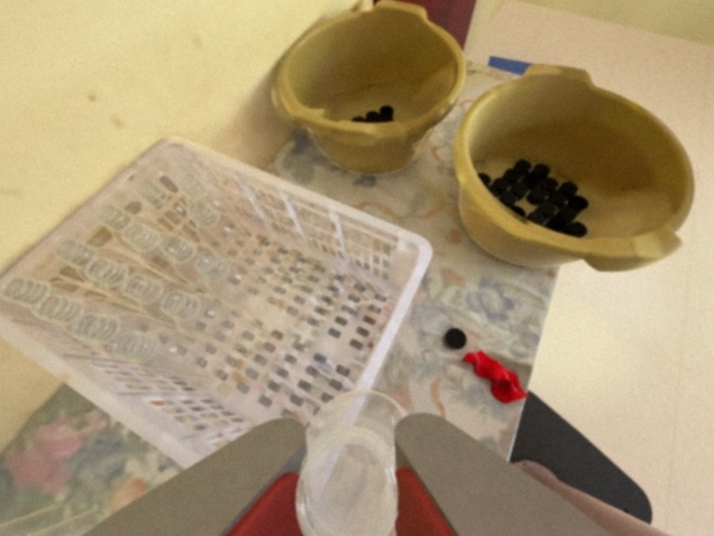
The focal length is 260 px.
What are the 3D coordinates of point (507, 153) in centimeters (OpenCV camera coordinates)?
(34.7, -25.8, 57.8)

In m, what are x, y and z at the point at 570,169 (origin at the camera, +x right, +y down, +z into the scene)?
(0.470, -0.213, 0.543)

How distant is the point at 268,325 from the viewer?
17.66 inches

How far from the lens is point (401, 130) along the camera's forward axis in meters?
0.43

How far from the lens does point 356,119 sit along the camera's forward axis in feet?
2.12

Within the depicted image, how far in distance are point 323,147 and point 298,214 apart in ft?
0.73

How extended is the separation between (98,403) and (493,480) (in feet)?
1.18

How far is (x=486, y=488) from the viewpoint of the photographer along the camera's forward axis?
5.6 cm

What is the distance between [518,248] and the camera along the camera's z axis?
40.7cm

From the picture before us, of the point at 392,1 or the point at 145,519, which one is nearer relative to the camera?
the point at 145,519

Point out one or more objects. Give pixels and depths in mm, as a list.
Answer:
- clear bottle (363, 463): 199 mm
- clear bottles (213, 364): 374 mm
- olive basin (316, 81): 627 mm
- white plastic crate (14, 327): 308 mm

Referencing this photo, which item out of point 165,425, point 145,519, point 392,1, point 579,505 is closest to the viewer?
point 145,519

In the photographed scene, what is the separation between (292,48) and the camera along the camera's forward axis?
0.56 m

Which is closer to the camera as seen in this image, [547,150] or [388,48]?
[547,150]

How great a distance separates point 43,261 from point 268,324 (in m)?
0.28

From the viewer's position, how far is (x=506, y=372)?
38.5 cm

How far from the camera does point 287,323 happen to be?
44.8 centimetres

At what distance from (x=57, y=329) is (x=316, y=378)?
335mm
